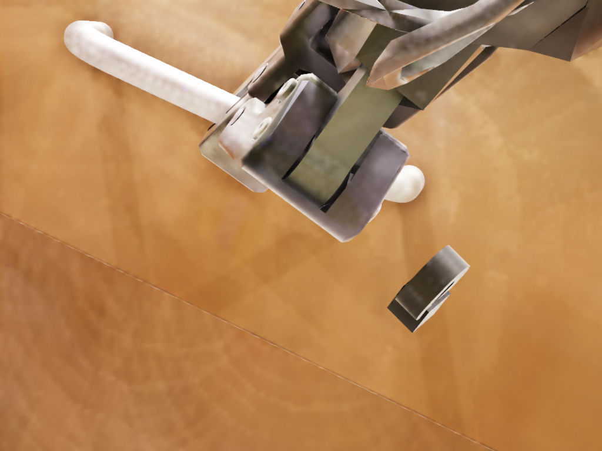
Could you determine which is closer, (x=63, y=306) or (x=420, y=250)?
(x=420, y=250)

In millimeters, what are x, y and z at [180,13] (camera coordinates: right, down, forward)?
(-34, -60, 414)

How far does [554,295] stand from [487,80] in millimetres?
62

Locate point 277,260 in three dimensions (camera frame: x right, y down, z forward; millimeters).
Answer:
(-7, 10, 418)

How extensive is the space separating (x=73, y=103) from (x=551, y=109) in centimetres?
13.5

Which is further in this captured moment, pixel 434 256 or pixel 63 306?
pixel 63 306

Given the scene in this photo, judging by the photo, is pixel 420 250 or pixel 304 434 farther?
pixel 304 434

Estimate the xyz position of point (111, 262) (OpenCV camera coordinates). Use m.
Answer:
(-0.055, 0.011, 0.425)

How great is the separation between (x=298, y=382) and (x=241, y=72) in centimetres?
33.7

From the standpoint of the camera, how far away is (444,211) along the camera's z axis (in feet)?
1.34

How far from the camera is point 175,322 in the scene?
734 millimetres

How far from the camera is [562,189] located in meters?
0.40

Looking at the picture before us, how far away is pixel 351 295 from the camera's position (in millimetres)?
416

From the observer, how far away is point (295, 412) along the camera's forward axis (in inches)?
28.73

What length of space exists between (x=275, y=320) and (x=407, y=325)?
21.7cm

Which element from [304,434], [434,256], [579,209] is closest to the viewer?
[434,256]

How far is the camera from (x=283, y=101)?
11.45 inches

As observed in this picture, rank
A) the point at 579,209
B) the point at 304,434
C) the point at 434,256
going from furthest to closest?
the point at 304,434 > the point at 579,209 > the point at 434,256

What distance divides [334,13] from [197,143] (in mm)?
113

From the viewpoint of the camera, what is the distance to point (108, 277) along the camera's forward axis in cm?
73.6

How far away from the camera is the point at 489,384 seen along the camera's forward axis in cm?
41.3

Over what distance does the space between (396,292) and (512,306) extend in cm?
3.2

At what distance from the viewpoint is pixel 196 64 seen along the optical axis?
415mm
